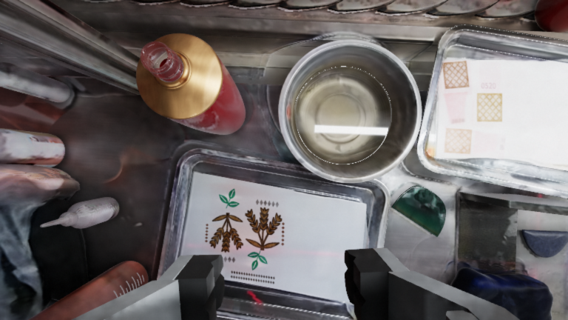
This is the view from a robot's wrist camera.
<question>In your own frame, how far and which ways do you need to move to touch the red bottle located at (171, 82)? (Unit: m) Just the number. Count right and down and forward as positive.</question>
<answer>-0.093, -0.096, 0.109</answer>
<question>What's the range from the camera to the metal tray located at (456, 36)? (Unit: m) Just the number.</question>
<answer>0.324</answer>
<question>Please estimate the fingertips' distance from the squeeze bottle located at (90, 214). (Unit: m) Just the number.</question>
<answer>0.357</answer>
<question>Teleop check: in the wrist view, should I jog up or down to line up with the metal tray located at (456, 36), and how far? (Unit: m) Just the number. Count down as positive.</question>
<answer>-0.199</answer>
